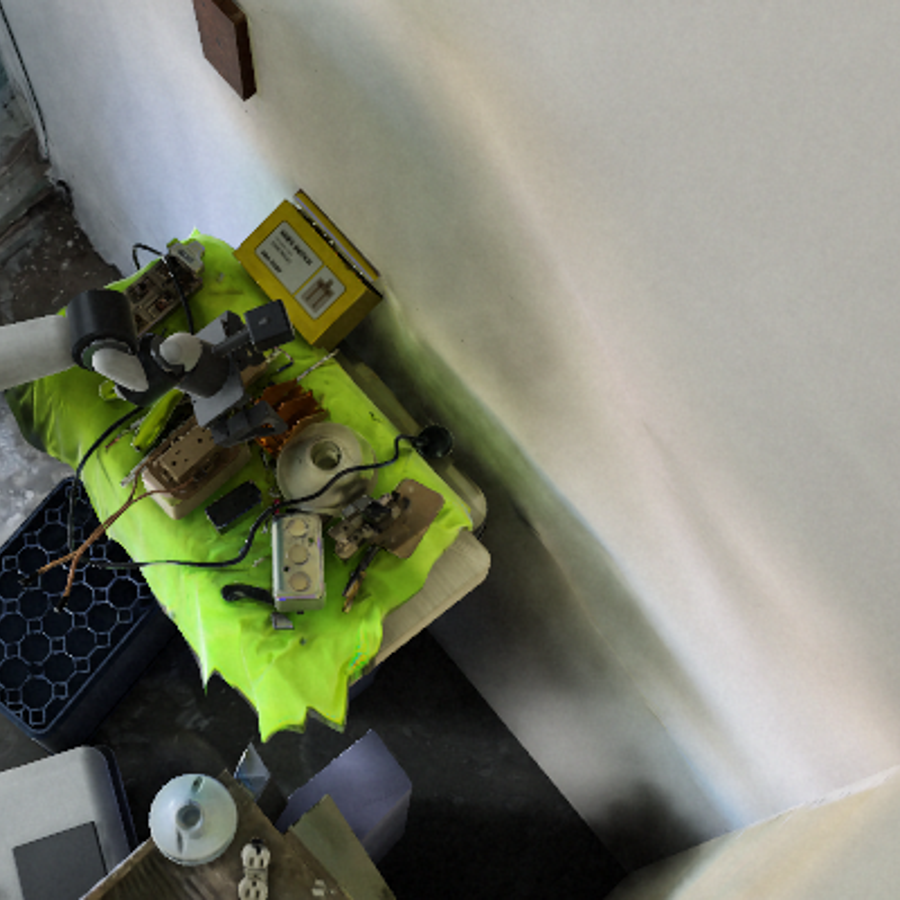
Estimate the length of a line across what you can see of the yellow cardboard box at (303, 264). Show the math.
Real size ~ 17.0 cm
Edge pixels: (263, 221), (359, 323)
Size in the image = sqrt((359 - 263)**2 + (323 - 221)**2) = 140 px
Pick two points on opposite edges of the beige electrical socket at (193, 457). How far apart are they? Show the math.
Real size ~ 6.7 cm
Edge pixels: (172, 434), (212, 478)
Size in the image = sqrt((212 - 172)**2 + (478 - 434)**2) = 59 px
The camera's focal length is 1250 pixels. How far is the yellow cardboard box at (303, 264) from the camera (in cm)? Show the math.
Depth = focal length * real size / size in the image = 1250 * 17.0 / 140 = 151.8 cm
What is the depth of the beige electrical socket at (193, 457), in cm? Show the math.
Depth = focal length * real size / size in the image = 1250 * 6.7 / 59 = 141.9 cm
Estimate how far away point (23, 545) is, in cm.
235.7
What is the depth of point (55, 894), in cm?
211.5
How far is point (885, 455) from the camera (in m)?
0.83
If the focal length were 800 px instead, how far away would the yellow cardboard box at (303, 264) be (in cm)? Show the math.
Depth = focal length * real size / size in the image = 800 * 17.0 / 140 = 97.1 cm
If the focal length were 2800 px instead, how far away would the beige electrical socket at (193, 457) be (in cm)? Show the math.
Depth = focal length * real size / size in the image = 2800 * 6.7 / 59 = 318.0 cm
